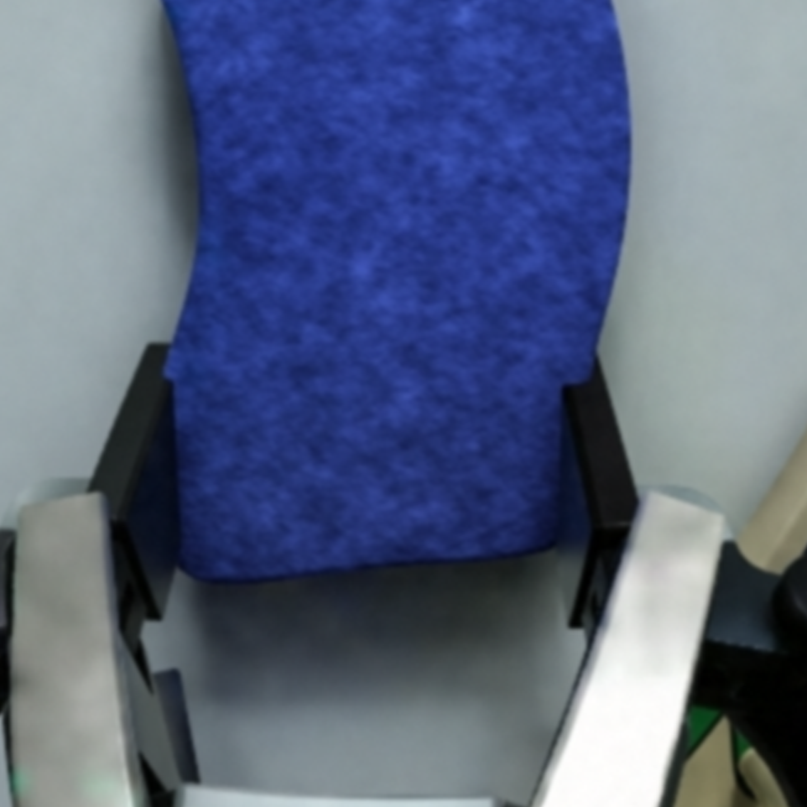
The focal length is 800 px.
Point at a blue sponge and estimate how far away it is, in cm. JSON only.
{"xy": [350, 355], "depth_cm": 11.1}
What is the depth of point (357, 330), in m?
0.111
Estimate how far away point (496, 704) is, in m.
0.134
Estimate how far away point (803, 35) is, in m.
0.128
